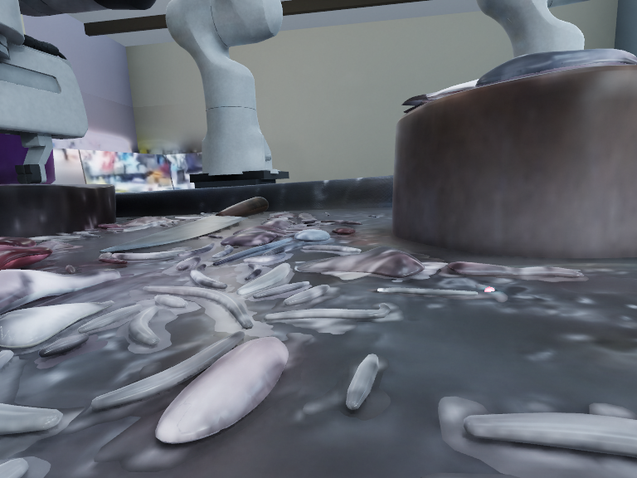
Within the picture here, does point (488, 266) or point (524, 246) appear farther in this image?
point (524, 246)

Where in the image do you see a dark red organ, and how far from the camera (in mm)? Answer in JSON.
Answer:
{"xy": [22, 256], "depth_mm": 232}

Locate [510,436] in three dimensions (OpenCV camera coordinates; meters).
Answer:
(0.035, 0.036, 0.064)

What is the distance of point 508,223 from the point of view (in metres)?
0.21

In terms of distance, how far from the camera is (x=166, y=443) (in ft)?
0.23

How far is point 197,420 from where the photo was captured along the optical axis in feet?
0.23

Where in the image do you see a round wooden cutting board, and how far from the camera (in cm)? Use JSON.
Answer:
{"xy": [476, 143], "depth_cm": 21.8}

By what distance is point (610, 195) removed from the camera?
0.19m

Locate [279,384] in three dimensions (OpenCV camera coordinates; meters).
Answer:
(-0.010, 0.036, 0.088)

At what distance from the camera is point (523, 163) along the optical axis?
20.4 centimetres

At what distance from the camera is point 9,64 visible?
30.7 cm

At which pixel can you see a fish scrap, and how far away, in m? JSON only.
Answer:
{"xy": [175, 301], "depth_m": 0.146}

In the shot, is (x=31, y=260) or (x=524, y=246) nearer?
(x=524, y=246)

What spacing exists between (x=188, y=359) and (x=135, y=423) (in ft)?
0.07

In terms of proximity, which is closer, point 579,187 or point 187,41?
point 579,187

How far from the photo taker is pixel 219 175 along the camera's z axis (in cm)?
76.8

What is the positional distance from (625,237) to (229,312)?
0.21m

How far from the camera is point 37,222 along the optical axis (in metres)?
0.40

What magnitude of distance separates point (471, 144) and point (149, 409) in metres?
0.22

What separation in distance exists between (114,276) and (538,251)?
0.796 feet
